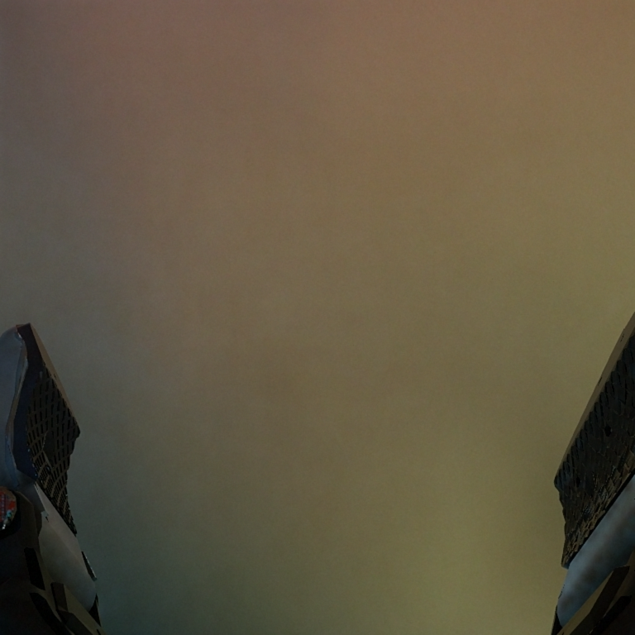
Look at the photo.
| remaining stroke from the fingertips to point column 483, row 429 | 0.05 metres |
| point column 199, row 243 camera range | 0.26 metres |
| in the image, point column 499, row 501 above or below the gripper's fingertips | below |
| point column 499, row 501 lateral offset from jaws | right by 0.08 metres |
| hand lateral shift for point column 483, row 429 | right by 0.07 metres |
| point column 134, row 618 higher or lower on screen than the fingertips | lower |
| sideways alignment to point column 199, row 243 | left by 0.05 metres |
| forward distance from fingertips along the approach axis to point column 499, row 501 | 0.03 metres |
